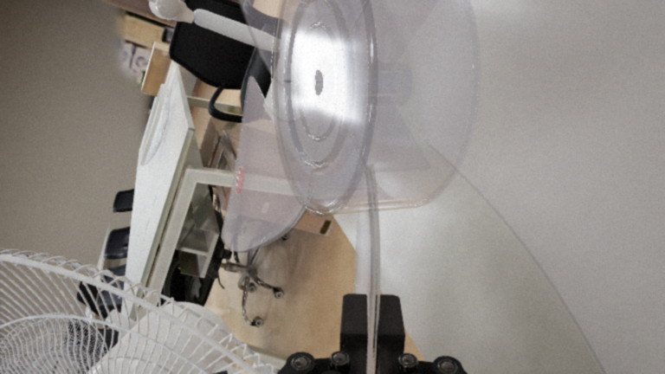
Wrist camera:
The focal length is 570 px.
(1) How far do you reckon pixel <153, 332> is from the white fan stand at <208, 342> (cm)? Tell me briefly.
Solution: Pixel <153, 332> and the white fan stand at <208, 342> are 22.1 cm apart.
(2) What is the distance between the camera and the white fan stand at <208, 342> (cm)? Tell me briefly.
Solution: The white fan stand at <208, 342> has a depth from the camera of 31.1 cm.
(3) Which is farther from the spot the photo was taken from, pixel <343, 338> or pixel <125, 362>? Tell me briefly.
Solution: Of pixel <343, 338> and pixel <125, 362>, the more remote from the camera is pixel <125, 362>.
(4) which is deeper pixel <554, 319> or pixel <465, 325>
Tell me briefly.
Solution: Comparing pixel <554, 319> with pixel <465, 325>, the object at greater depth is pixel <465, 325>.
